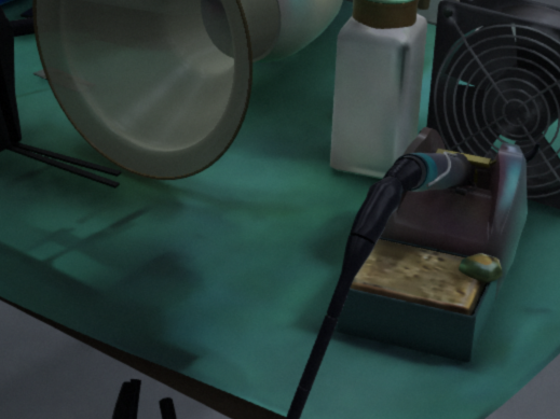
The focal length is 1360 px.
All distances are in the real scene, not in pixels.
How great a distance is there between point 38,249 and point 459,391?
27.7 cm

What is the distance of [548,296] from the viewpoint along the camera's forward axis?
0.80m

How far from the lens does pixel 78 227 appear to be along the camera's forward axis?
33.67 inches

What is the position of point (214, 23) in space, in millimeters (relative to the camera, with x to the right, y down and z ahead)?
(-47, -133, 971)

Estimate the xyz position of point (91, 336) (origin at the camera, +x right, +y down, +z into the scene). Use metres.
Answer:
(-0.103, 0.070, 0.751)

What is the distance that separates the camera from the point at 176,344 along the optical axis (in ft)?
2.46

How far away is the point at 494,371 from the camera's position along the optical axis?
731mm

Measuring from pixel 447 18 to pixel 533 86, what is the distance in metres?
0.07

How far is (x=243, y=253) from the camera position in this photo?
834mm

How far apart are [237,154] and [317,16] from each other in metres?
0.11

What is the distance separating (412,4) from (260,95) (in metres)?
0.20

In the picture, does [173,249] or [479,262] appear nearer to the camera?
[479,262]

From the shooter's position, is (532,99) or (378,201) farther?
(532,99)

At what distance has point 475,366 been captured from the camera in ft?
2.42

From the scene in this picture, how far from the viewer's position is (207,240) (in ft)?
2.78

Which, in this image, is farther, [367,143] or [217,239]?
[367,143]

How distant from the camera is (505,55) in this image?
89.9 centimetres
